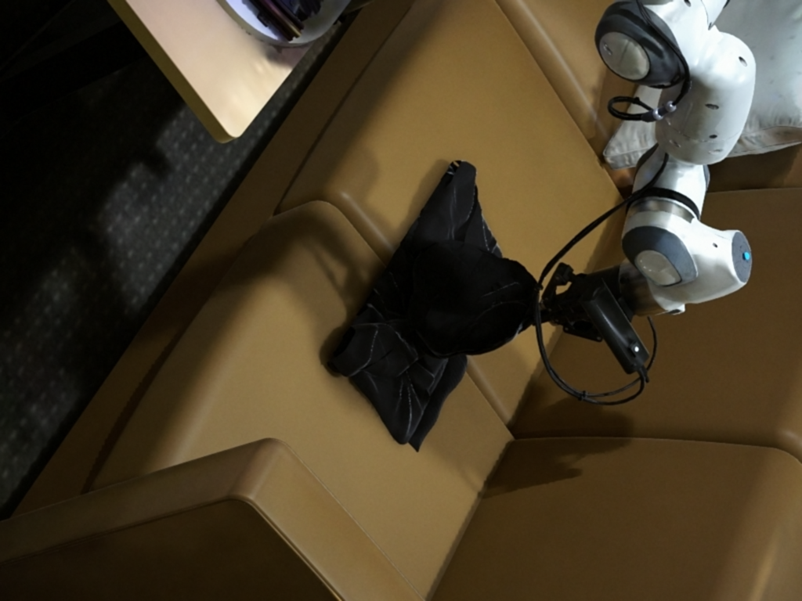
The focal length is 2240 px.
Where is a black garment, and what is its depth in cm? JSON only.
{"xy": [411, 355], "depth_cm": 315.8}
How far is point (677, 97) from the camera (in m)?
2.719
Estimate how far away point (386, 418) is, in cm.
314.6
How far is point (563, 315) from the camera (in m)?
3.164
